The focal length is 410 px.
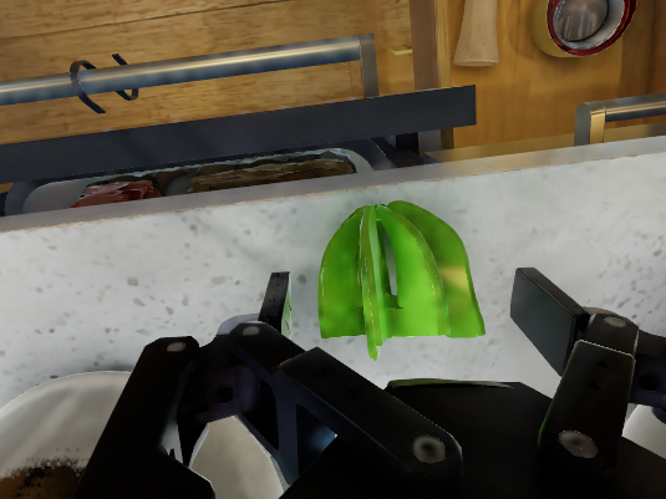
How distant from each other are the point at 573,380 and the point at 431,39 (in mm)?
354

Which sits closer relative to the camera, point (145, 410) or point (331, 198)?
point (145, 410)

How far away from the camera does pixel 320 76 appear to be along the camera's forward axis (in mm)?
995

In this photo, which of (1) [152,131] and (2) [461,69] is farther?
(2) [461,69]

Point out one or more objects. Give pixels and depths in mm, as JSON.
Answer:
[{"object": "measuring cup", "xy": [593, 16], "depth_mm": 391}]

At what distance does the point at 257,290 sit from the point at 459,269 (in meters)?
0.091

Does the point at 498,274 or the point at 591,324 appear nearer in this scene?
the point at 591,324

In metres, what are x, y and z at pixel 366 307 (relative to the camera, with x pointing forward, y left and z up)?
(0.130, -0.011, -0.017)

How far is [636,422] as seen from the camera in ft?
0.589

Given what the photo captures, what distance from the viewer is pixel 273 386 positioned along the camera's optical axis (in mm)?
97

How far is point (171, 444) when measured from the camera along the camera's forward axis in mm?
87

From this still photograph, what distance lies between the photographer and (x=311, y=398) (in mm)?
85

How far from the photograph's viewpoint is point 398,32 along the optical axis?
0.961 meters

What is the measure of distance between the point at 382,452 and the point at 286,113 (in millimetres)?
164

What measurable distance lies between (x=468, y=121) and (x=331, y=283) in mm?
114

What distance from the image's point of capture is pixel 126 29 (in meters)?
0.954

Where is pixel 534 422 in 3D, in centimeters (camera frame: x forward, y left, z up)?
(8.6, -4.1, -3.4)

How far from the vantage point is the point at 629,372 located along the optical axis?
0.089 metres
